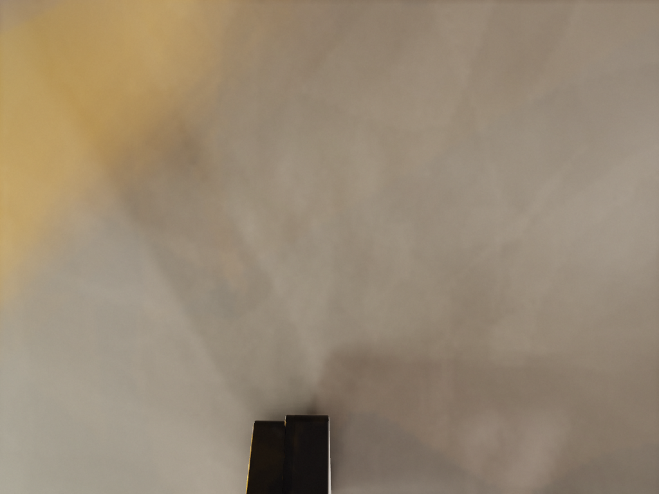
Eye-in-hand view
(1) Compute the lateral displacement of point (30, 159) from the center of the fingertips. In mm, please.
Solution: Just about 49 millimeters to the left.
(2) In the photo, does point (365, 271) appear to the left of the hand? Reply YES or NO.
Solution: NO
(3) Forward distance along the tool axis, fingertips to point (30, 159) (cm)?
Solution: About 4.4 centimeters, forward only.
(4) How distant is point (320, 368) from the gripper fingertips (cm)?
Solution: Around 1.6 centimeters, I'd say.
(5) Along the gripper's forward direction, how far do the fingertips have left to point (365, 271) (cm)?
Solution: Still 0.9 centimeters.
